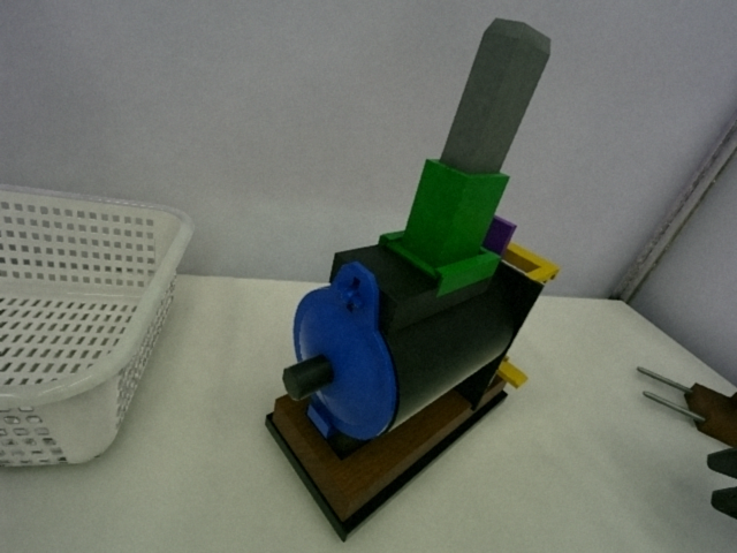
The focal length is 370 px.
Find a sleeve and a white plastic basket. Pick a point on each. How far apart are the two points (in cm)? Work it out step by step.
Sleeve: pixel (440, 198), depth: about 21.5 cm
White plastic basket: pixel (80, 410), depth: about 22.8 cm
Gap across the image: about 25.7 cm
Depth gap = 22.8 - 21.5 = 1.3 cm
Distance = sqrt(gap across the image^2 + depth gap^2) = sqrt(25.7^2 + 1.3^2) = 25.7 cm
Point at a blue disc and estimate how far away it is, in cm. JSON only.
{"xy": [341, 364], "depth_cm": 22.0}
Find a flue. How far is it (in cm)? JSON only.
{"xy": [507, 61], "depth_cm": 17.9}
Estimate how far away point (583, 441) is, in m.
0.40
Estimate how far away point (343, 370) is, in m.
0.22
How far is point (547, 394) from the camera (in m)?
0.45
